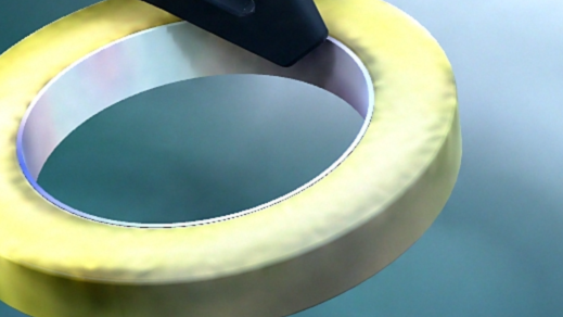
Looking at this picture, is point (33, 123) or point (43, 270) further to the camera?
point (33, 123)

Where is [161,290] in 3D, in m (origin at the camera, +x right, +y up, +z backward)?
(-0.022, -0.025, -0.497)

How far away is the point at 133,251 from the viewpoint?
0.50 metres

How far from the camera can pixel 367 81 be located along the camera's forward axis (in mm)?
540

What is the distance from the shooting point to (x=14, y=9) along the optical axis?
69.0 centimetres

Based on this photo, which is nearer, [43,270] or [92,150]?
[43,270]

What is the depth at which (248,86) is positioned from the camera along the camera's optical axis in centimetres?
65.0

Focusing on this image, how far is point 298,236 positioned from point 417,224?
0.03 meters

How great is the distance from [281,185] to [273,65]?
0.05m

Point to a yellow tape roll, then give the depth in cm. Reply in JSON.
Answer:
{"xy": [85, 253], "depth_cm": 50.5}

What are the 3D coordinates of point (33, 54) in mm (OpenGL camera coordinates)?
(-52, 22, -562)

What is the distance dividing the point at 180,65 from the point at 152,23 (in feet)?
0.04

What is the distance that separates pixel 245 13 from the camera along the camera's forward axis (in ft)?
1.81

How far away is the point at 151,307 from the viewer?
500 mm

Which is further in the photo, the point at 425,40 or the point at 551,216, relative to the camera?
the point at 551,216

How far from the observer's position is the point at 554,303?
22.51 inches

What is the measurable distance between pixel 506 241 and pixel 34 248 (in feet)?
0.42

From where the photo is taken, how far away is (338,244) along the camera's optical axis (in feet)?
1.65
